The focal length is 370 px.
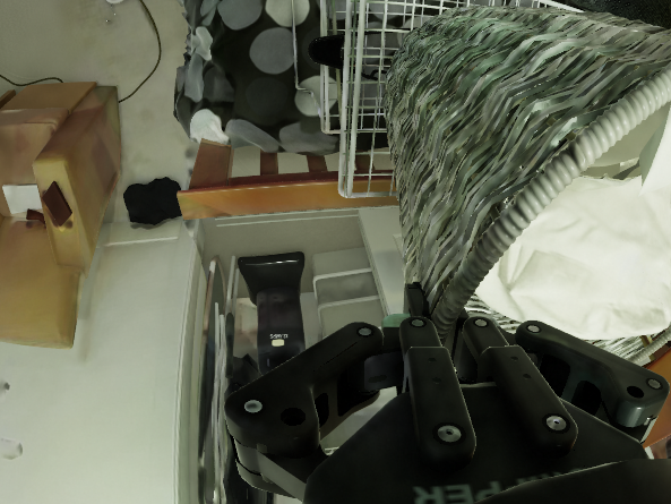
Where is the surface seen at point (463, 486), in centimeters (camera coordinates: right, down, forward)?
(2.5, 4.6, 5.9)

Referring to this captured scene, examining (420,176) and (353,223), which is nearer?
(420,176)

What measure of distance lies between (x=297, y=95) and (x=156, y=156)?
1.122 m

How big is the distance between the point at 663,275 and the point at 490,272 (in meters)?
0.133

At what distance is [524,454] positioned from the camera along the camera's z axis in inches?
2.55

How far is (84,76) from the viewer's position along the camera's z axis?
1.162 m

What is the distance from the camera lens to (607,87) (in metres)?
0.087

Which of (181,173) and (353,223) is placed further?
(353,223)

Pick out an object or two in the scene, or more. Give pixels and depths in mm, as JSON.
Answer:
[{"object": "basket", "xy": [599, 71], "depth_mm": 93}, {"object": "white wire shelf rack", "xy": [325, 73], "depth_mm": 477}, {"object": "black cloth", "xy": [155, 199], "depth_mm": 1624}, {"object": "black handheld appliance", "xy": [281, 313], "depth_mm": 2020}]

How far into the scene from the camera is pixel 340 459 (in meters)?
0.069

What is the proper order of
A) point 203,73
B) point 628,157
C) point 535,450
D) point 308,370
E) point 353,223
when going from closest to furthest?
point 535,450 < point 308,370 < point 628,157 < point 203,73 < point 353,223

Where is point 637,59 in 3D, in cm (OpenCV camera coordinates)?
(10.5, -6.7, 8.6)

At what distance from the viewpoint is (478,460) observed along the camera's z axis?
65mm

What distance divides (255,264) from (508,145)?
2002mm

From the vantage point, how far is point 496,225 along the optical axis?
0.101m

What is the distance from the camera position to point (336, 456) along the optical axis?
2.76 inches

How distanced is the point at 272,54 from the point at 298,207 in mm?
297

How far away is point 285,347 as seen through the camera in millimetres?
1898
